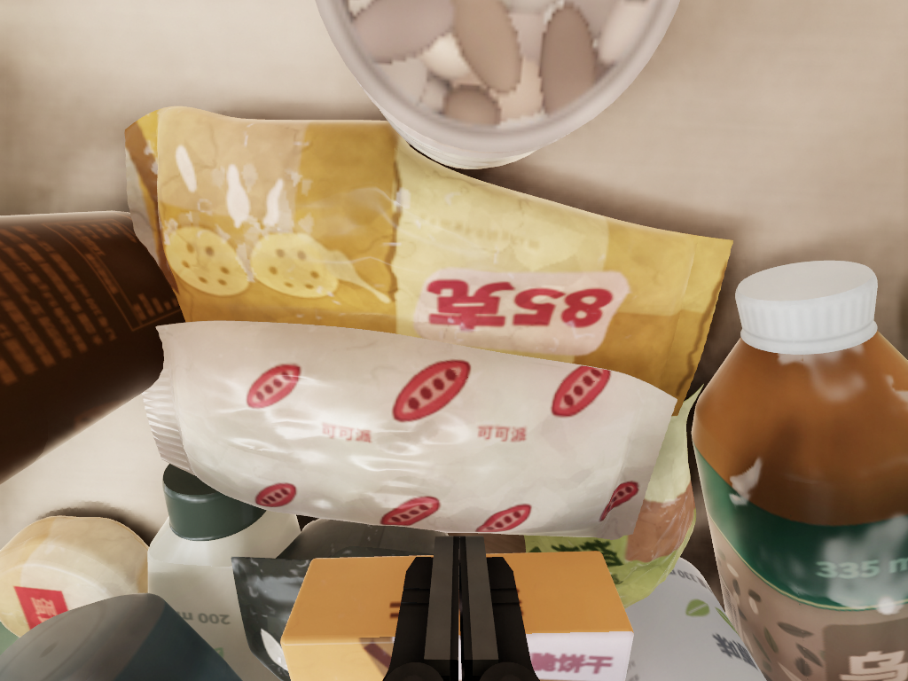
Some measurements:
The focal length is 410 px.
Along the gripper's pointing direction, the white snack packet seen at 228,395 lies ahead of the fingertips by 0.012 meters.
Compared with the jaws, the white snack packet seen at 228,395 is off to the left.
